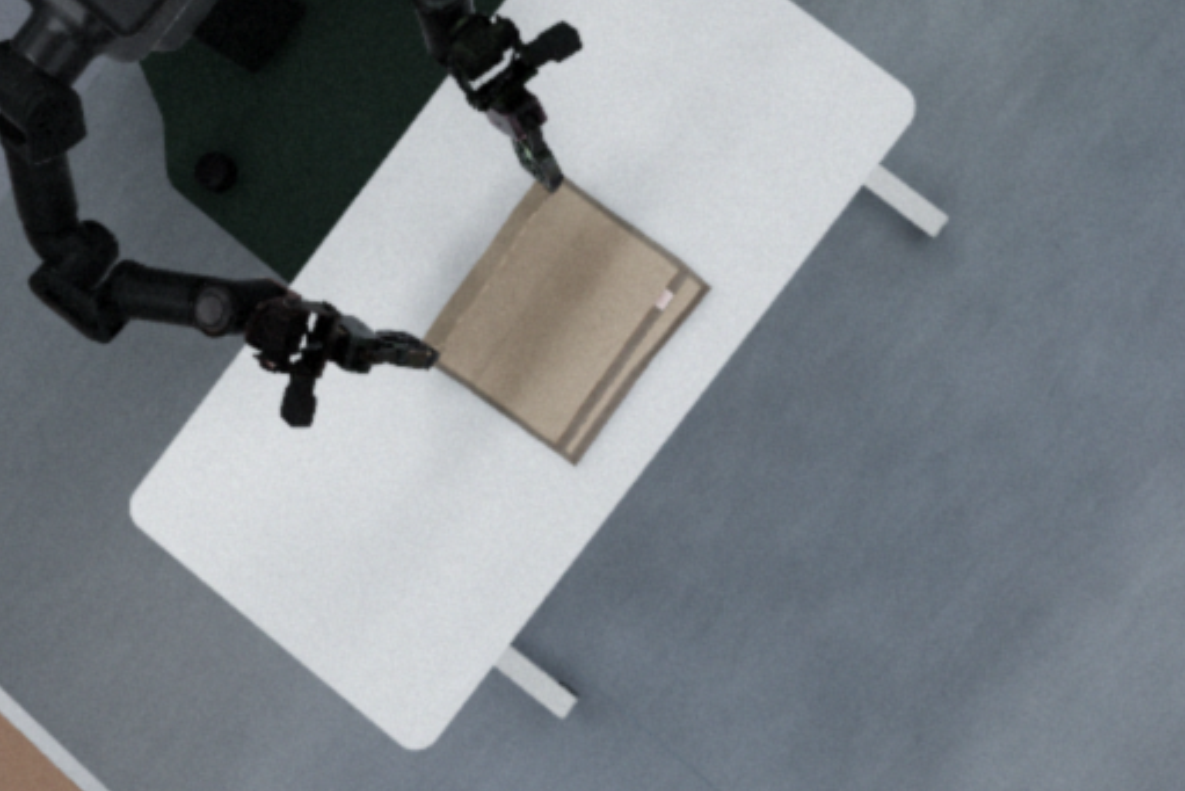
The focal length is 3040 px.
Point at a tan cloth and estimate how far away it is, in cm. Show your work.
Location: (553, 316)
Opposite edges: (495, 408), (630, 224)
Span in pixels = sqrt((630 - 495)**2 + (408 - 224)**2) = 228 px
True span ~ 33.2 cm
Distance = focal length * true span / span in pixels = 3040 * 33.2 / 228 = 442.7 cm
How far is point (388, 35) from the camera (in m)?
4.979
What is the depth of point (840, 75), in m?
4.368
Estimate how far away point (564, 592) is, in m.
5.211
